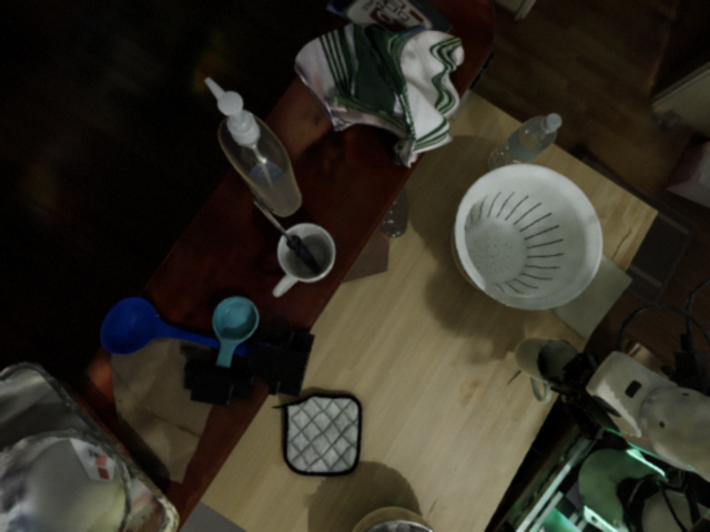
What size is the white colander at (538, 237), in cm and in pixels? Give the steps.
Physical size ≈ 26.6 cm
Edge pixels: (454, 237), (602, 237)
Size in the image = 602 - 454 = 148 px
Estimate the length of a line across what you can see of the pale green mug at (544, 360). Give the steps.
Physical size ≈ 9.1 cm
Edge pixels: (529, 376), (565, 340)
Size in the image = √((565 - 529)² + (376 - 340)²) = 51 px
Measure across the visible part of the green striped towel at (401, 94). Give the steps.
Physical size ≈ 26.8 cm
Edge pixels: (305, 84), (459, 100)
Size in the image = √((459 - 305)² + (100 - 84)²) = 155 px
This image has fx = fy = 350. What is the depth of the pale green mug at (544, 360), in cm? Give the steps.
Depth = focal length × physical size / size in the image = 350 × 9.1 / 51 = 62.5 cm
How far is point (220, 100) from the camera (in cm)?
32.9
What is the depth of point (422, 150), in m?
0.596
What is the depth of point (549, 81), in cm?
182.8
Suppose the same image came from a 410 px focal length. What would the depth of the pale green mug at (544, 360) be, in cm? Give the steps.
Depth = focal length × physical size / size in the image = 410 × 9.1 / 51 = 73.2 cm
